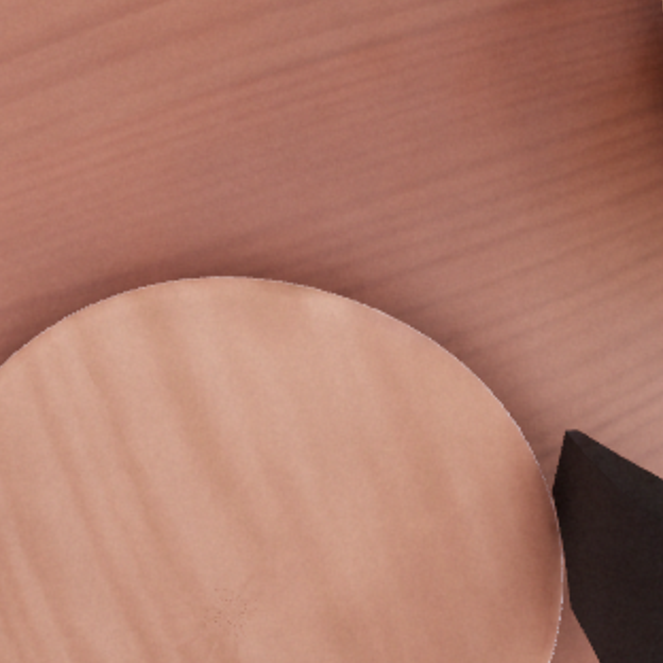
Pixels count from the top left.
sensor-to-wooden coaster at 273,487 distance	0.078 m
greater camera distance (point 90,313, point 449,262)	point 449,262
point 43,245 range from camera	0.098 m
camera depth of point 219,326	0.081 m
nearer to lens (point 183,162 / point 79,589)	point 79,589
